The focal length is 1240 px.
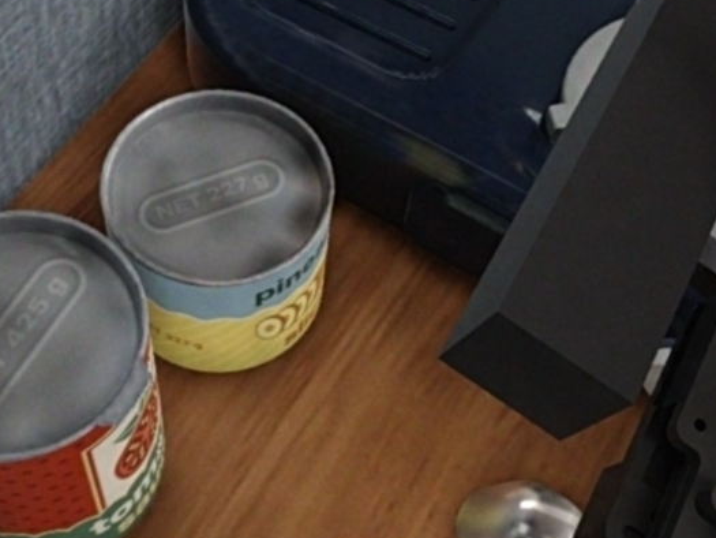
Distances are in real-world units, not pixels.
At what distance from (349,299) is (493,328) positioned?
20.4cm

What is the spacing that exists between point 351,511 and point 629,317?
0.18 metres

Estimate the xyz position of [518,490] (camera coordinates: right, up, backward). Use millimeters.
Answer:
(45, -63, -359)

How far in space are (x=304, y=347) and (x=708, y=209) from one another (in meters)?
0.20

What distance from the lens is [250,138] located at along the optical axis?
36.5 cm

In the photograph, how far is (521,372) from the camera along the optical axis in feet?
0.66

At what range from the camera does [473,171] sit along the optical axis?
0.37 m

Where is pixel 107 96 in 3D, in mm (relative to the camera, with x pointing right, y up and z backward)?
(-92, 63, -447)

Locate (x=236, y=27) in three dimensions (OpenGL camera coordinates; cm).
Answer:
(-3.9, 7.7, -39.1)

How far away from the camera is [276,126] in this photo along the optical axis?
368 millimetres

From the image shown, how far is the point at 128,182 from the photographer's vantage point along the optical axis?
1.162 feet

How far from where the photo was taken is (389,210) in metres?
0.40

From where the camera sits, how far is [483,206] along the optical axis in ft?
1.23

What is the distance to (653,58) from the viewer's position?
0.22 m

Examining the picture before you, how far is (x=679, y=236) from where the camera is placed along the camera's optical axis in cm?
20.5

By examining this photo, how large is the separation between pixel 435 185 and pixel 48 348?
13.4 cm
